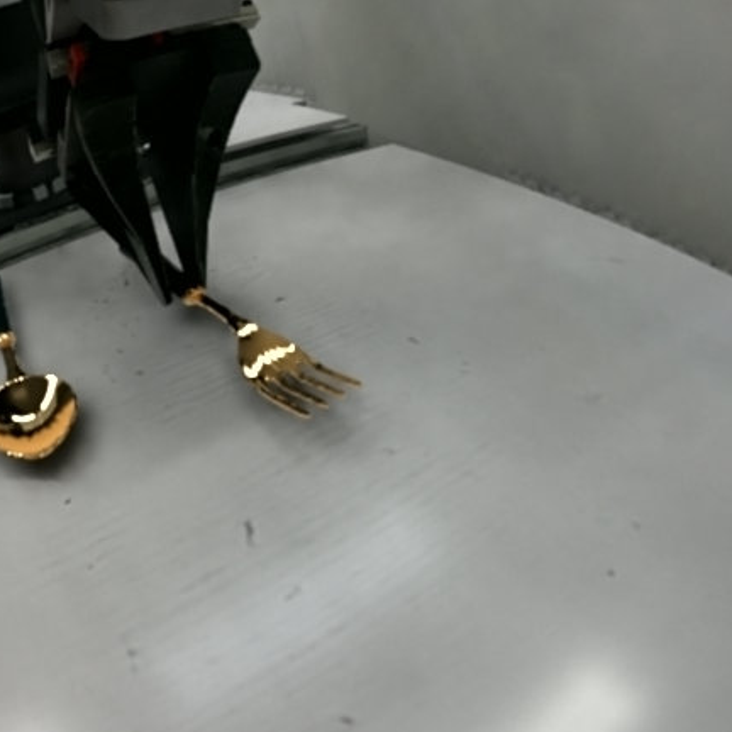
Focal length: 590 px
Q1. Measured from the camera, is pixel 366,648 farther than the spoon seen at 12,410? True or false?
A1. false

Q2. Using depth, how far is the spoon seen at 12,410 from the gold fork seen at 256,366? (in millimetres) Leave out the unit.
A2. 105

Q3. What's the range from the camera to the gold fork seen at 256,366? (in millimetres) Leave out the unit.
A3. 211

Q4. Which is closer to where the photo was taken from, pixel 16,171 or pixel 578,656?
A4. pixel 578,656

